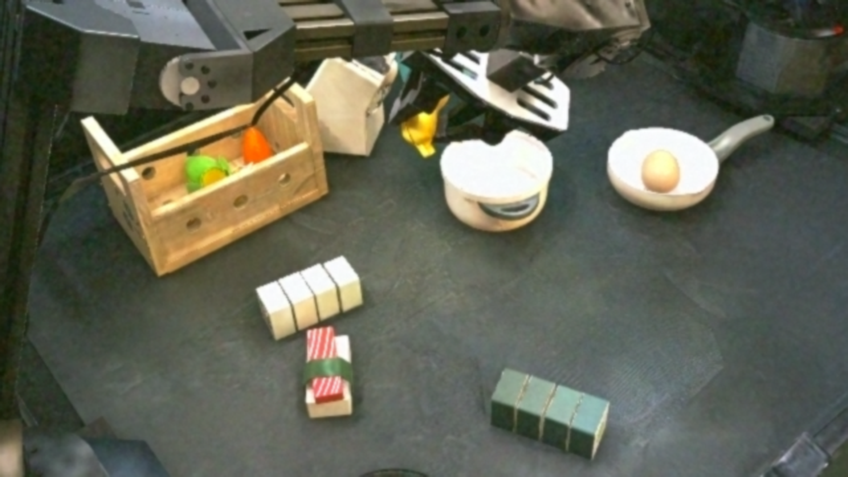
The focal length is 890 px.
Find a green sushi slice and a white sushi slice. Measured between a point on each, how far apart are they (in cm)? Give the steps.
Green sushi slice: pixel (535, 388), depth ≈ 72.2 cm
White sushi slice: pixel (323, 285), depth ≈ 81.7 cm
Offset in the image plane ≈ 20.0 cm
Depth offset = 81.7 - 72.2 = 9.5 cm
Distance = √(offset in the image plane² + depth offset²) = √(20.0² + 9.5²) = 22.1 cm
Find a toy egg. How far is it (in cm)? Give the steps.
Location: (660, 180)
Edge pixels: (641, 171), (680, 171)
Apparent span = 680 - 641 = 39 px
Real span ≈ 4.0 cm
Depth = focal length × real span / apparent span = 890 × 4.0 / 39 = 91.3 cm
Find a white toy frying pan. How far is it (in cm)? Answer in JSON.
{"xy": [696, 166], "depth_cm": 96.5}
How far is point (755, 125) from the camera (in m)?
0.96
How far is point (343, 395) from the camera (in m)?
0.74
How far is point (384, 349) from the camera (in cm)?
80.7
